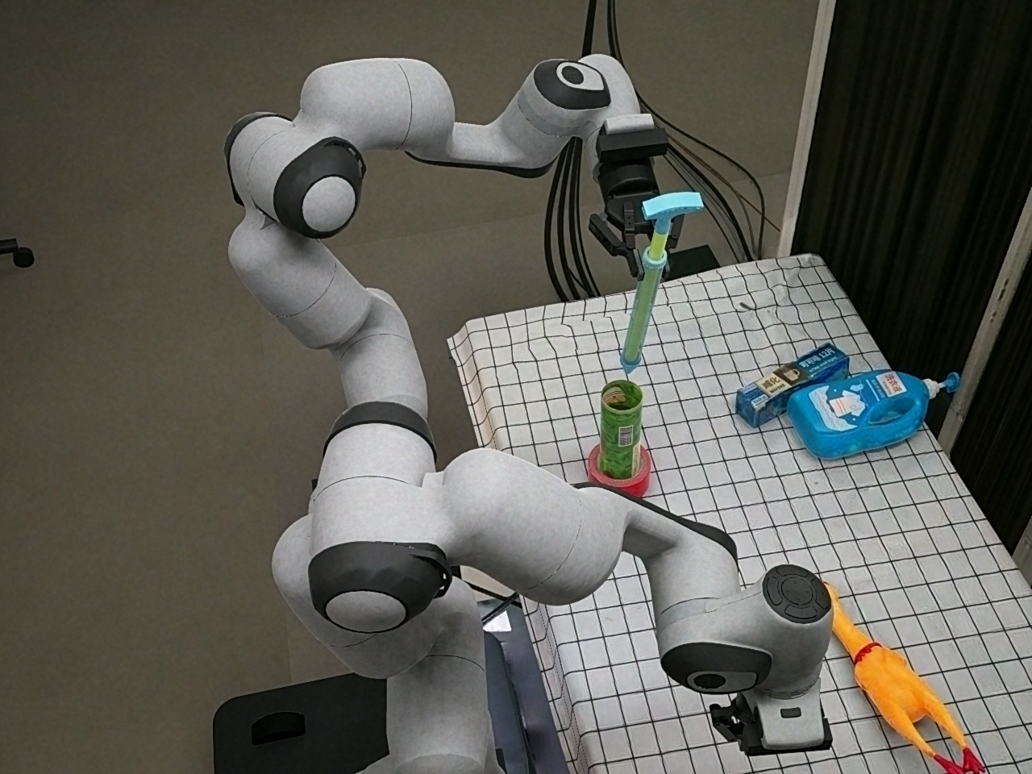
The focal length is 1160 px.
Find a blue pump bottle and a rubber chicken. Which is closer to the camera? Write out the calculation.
Blue pump bottle: at (894, 411), depth: about 193.0 cm
Rubber chicken: at (889, 692), depth: about 156.5 cm
Depths: 156.5 < 193.0
Closer to the camera: rubber chicken
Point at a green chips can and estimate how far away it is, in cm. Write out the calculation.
Position in the image: (626, 393)
Edge pixels: (600, 429), (640, 430)
Size in pixels = sqrt((640 - 600)^2 + (430 - 429)^2) = 40 px
Actual size: about 6.3 cm
Distance from the camera = focal length * actual size / size in pixels = 1160 * 6.3 / 40 = 182.7 cm
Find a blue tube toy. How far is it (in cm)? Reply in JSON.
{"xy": [635, 332], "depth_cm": 161.6}
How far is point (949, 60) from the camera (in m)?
2.100
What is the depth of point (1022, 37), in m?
1.951
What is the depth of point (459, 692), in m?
1.225
